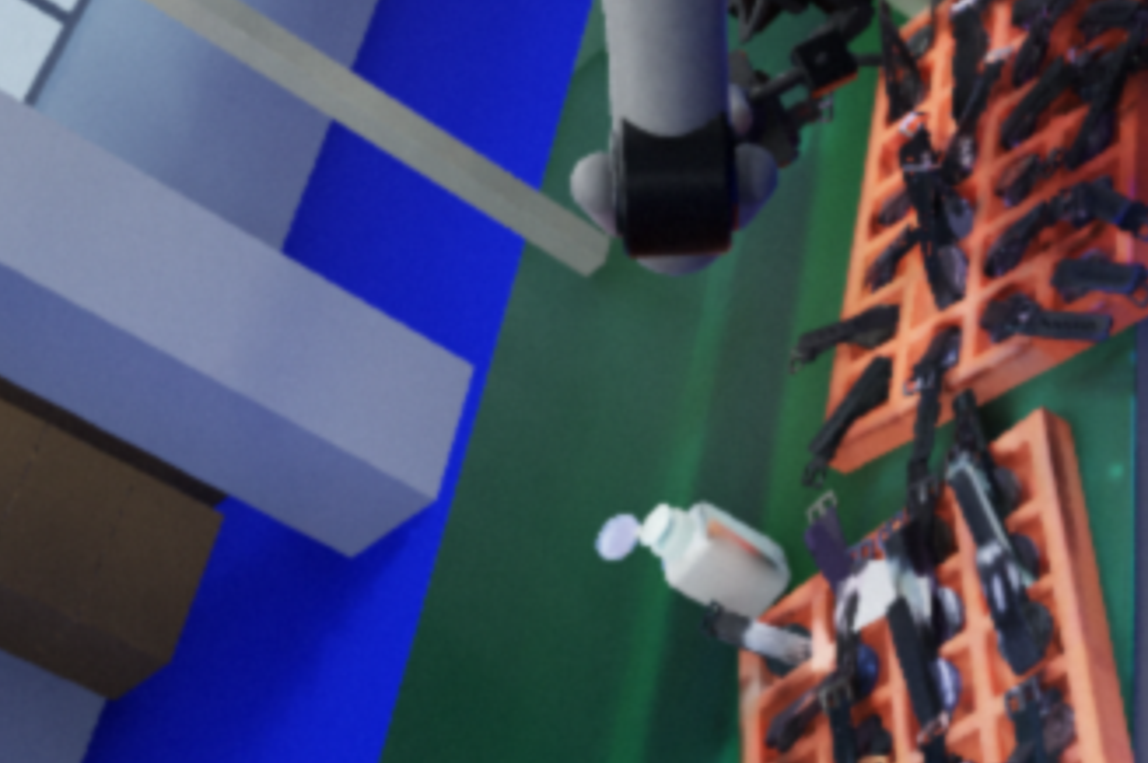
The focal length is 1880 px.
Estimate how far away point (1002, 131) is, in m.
1.568
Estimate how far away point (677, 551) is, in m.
1.507
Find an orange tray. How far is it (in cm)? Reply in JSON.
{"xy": [953, 715], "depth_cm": 125.7}
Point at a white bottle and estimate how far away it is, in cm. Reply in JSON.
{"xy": [729, 558], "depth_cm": 150.7}
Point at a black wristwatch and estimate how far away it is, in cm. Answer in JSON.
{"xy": [869, 327], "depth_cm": 156.8}
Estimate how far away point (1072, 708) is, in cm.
115.7
